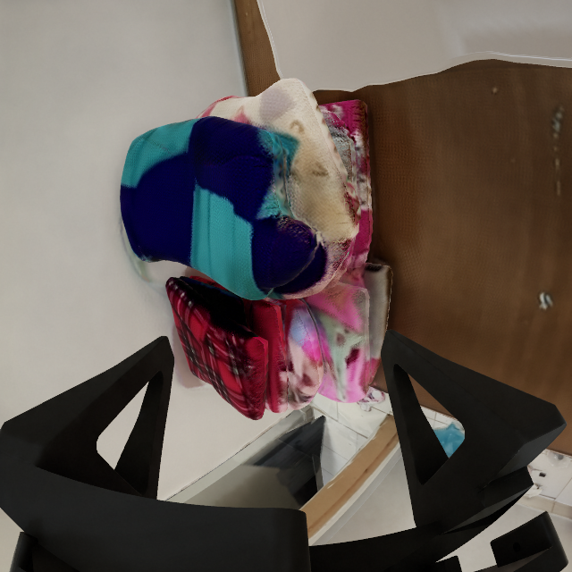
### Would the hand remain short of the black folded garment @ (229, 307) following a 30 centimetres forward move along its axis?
no

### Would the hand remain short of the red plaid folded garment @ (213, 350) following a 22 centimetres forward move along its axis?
no

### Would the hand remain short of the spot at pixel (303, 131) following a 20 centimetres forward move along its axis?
no

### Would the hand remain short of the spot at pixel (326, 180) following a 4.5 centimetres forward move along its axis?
yes

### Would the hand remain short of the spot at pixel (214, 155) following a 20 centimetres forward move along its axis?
no

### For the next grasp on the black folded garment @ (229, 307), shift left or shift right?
left

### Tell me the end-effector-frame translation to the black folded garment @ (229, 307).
left by 4.1 centimetres, down by 6.4 centimetres, forward by 12.2 centimetres

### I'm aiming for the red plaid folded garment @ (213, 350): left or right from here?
left

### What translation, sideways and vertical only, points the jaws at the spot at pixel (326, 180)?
right by 3.4 centimetres, up by 4.8 centimetres

